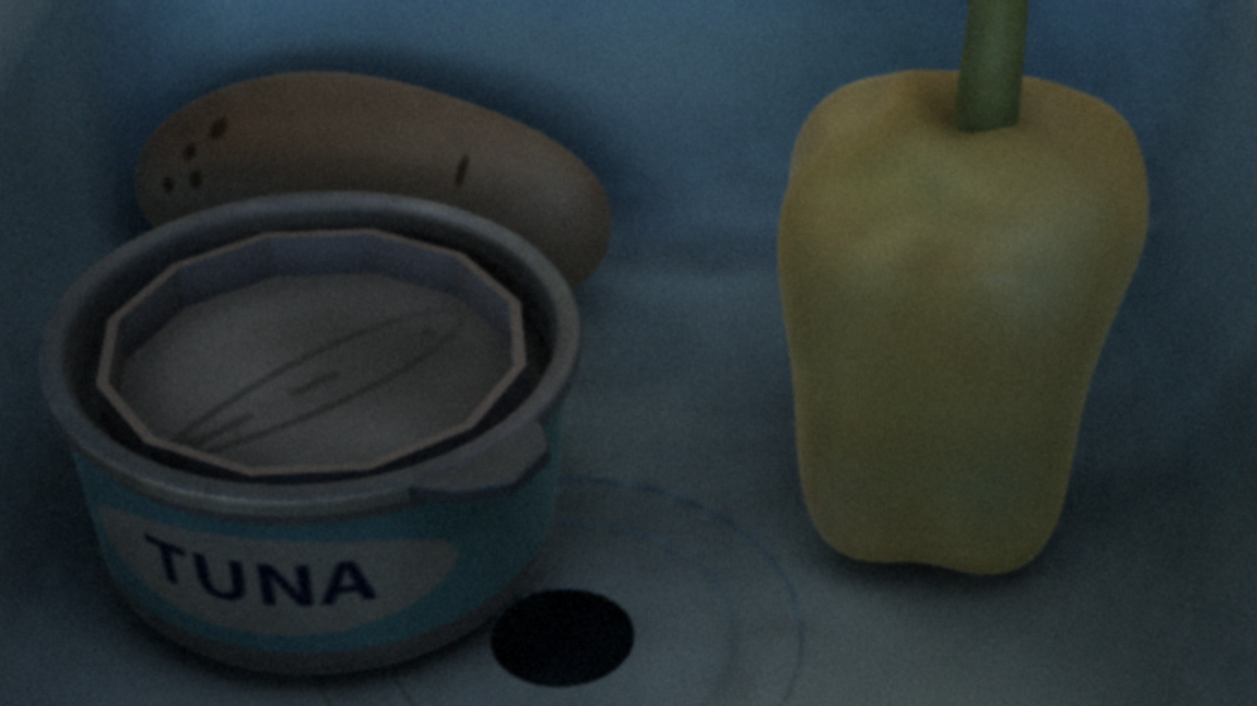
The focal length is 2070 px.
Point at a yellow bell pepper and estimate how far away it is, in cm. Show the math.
Location: (941, 217)
Opposite edges: (777, 261), (1121, 301)
Span in the image = sqrt((1121 - 777)**2 + (301 - 261)**2) = 346 px
Actual span ~ 4.0 cm
Distance from the camera = focal length * actual span / span in the image = 2070 * 4.0 / 346 = 23.9 cm
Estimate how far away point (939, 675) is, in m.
0.255
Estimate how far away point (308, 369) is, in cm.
26.1
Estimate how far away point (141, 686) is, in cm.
25.1
